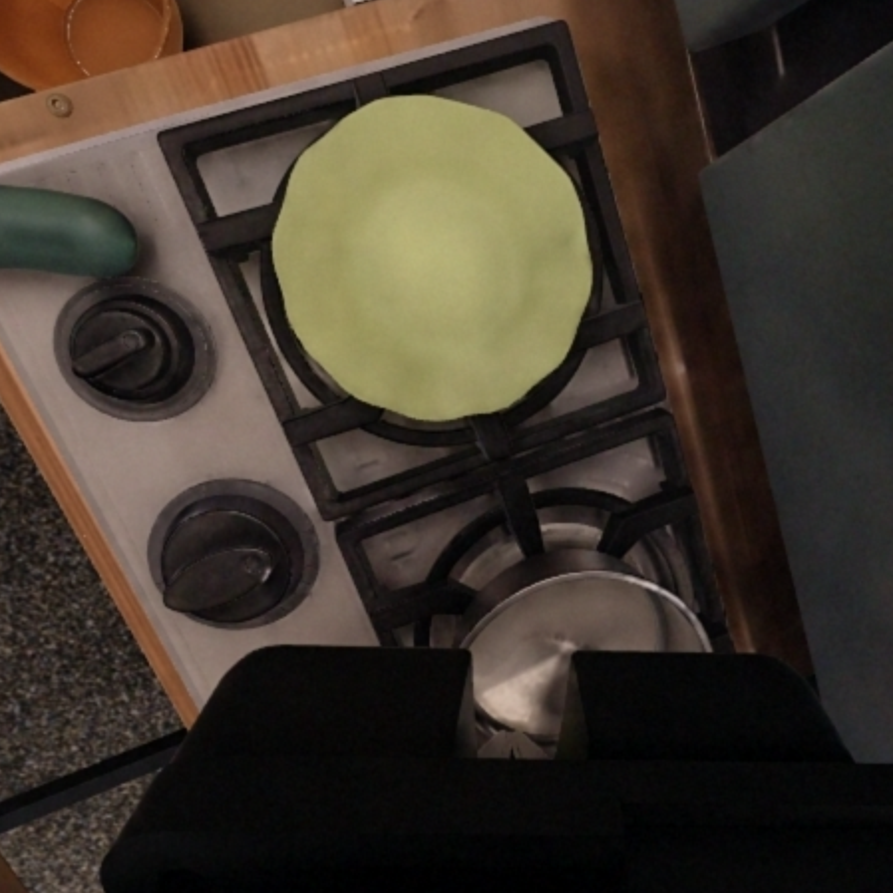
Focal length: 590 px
How much farther forward along the approach axis is the green cucumber than the fingertips?
7 cm
How much farther forward along the approach axis is the yellow-green plate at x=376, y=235 than the fingertips?
9 cm
How much farther forward along the approach axis is the surface at x=374, y=410 than the fingertips?
8 cm
How much farther forward along the approach axis is the knob at pixel x=136, y=360 than the fingertips?
8 cm
Looking at the image, how far left or right of the fingertips is the surface at x=374, y=410?
left: 5 cm
